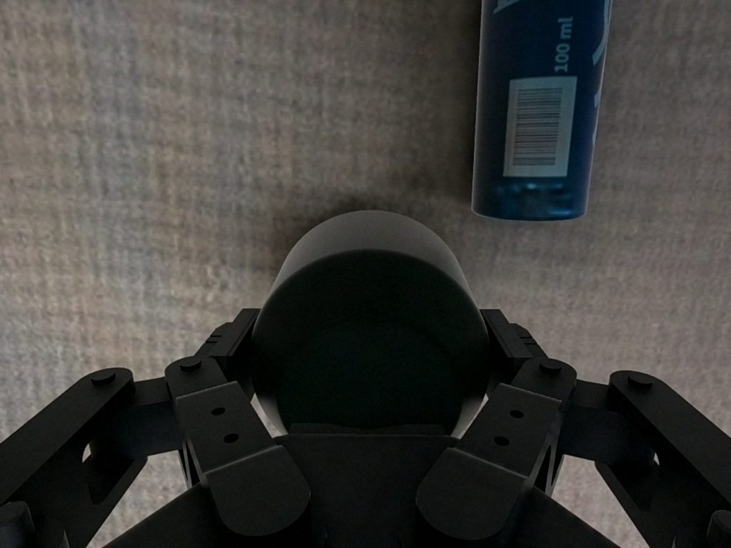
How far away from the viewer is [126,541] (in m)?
0.063

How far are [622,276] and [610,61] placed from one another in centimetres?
9.0

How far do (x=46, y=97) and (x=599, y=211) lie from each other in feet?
0.757

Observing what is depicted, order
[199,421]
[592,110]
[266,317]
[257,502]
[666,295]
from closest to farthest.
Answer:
[257,502], [199,421], [266,317], [592,110], [666,295]

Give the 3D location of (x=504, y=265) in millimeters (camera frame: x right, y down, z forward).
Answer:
(61, -4, 194)

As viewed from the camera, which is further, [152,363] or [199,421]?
[152,363]

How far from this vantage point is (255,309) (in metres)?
0.147

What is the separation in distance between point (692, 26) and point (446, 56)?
0.310 ft

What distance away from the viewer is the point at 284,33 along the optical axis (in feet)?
0.553

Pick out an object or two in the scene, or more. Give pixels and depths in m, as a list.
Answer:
- black dice cup (410, 312): 0.107 m
- blue bottle (532, 175): 0.145 m

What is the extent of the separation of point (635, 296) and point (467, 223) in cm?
8.5

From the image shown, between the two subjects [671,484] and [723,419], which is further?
[723,419]

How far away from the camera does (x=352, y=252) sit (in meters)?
0.118

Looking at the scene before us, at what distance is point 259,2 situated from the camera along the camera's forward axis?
166mm

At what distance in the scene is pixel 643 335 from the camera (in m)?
0.204

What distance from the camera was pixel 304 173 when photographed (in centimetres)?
18.3

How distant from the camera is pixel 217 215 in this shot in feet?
0.614

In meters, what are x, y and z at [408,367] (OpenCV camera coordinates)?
(0.011, 0.023, 0.108)
